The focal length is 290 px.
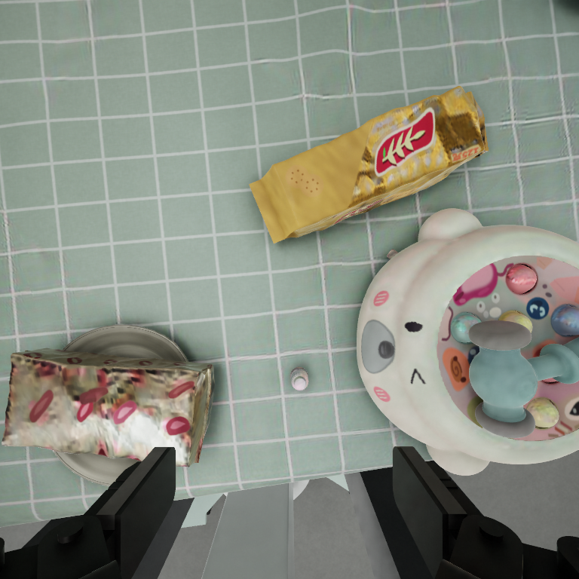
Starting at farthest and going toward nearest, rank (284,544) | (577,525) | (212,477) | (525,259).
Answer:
(577,525) > (284,544) > (212,477) > (525,259)

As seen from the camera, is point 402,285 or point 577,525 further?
point 577,525

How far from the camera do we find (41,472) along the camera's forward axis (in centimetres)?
26.8

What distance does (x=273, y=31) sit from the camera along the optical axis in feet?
0.883

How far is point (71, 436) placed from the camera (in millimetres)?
222

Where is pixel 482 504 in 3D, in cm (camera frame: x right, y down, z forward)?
(62.3, 69.7, 94.4)

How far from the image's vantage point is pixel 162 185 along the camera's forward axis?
26.9 centimetres

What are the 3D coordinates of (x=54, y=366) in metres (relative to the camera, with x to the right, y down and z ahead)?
(-0.181, 0.059, 0.225)

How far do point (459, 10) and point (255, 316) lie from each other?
1.113 feet

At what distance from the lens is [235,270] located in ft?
0.881

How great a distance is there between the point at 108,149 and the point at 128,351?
18.7 centimetres

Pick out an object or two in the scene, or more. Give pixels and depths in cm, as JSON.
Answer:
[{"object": "yellow biscuit packet", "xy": [405, 142], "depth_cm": 22.8}, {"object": "blue toy hammer", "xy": [509, 386], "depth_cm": 18.0}, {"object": "silvery beige packet", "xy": [90, 402], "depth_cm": 22.3}]

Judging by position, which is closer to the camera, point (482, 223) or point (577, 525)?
point (482, 223)

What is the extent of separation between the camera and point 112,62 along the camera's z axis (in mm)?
269

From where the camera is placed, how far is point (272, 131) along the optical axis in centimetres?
26.9

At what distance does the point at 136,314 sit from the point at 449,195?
1.010 ft

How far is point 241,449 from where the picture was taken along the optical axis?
0.877 ft

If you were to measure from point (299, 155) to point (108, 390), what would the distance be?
0.234m
